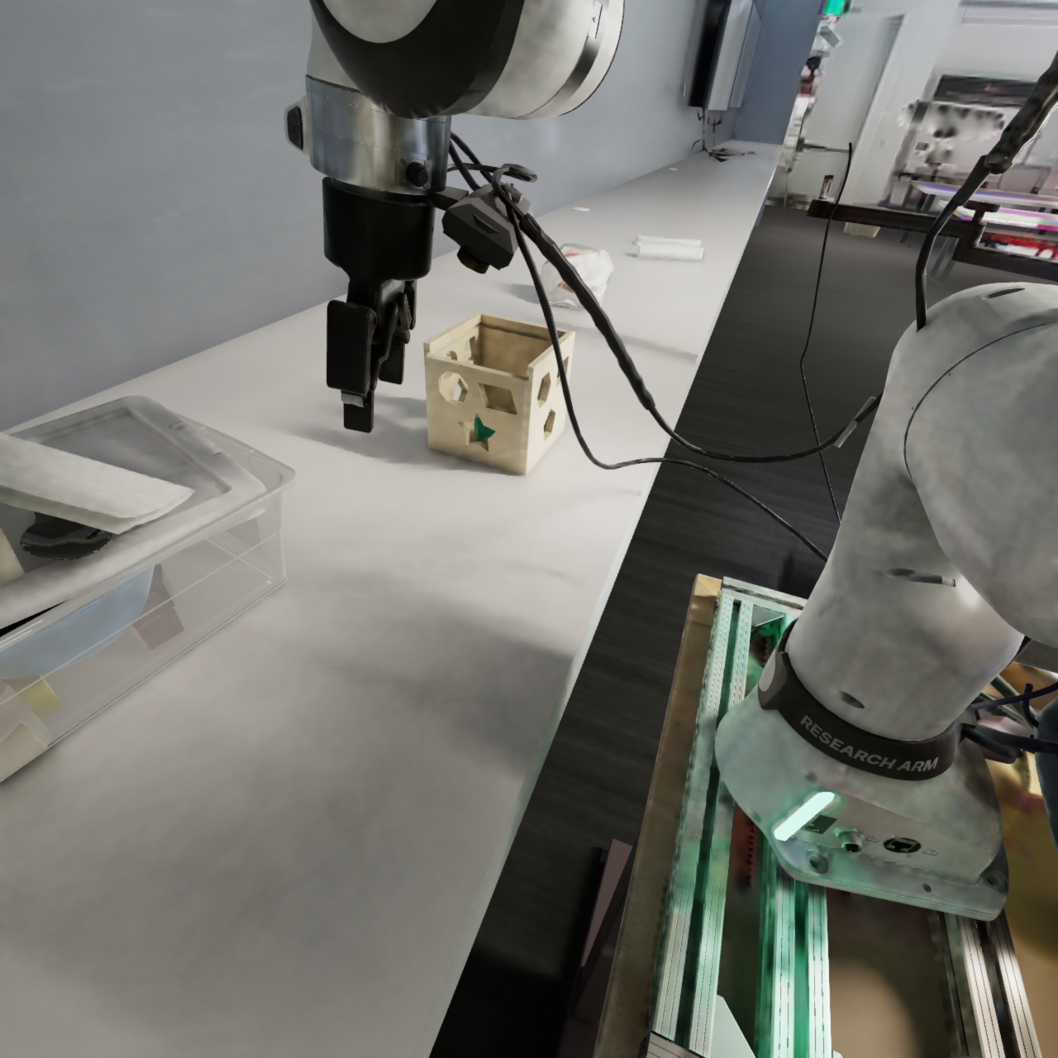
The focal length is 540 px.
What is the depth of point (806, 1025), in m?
0.361
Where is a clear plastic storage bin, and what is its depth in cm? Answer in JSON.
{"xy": [45, 682], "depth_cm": 35.2}
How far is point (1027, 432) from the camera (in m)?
0.207
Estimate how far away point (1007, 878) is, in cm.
41.1
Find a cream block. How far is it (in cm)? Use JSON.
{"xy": [27, 743], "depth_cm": 35.9}
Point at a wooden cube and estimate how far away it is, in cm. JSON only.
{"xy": [522, 381], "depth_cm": 60.9}
